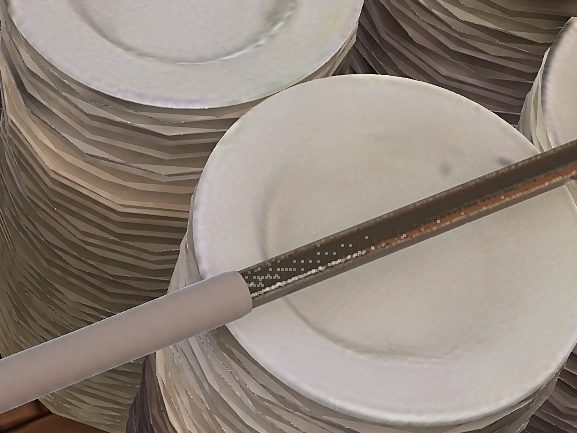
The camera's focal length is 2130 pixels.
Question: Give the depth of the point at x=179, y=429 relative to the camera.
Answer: 1.30 meters

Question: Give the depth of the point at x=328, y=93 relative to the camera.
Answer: 1.28 meters

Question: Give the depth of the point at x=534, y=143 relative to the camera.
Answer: 1.32 meters

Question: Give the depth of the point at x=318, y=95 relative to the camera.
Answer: 1.27 meters

